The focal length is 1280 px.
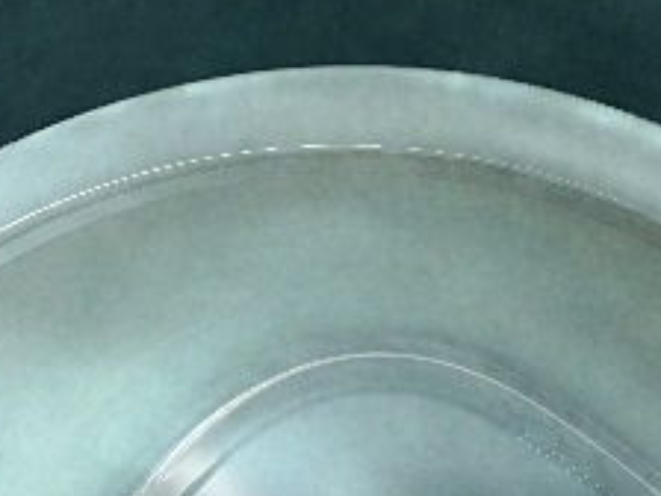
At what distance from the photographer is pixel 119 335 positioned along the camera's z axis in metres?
0.259

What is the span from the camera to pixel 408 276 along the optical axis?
0.256 metres

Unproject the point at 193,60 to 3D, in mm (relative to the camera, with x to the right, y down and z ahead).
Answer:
(-31, -44, 310)

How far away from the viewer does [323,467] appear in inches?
11.18

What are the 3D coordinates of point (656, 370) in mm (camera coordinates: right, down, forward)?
(63, 24, 240)

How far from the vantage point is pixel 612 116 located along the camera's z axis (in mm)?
203

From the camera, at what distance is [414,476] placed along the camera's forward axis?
0.279 meters

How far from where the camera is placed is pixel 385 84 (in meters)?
0.211

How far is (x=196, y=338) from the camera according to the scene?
0.890ft

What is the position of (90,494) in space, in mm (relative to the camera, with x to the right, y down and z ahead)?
(-51, 54, 286)

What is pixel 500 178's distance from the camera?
20.8 centimetres

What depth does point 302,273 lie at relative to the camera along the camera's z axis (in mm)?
258
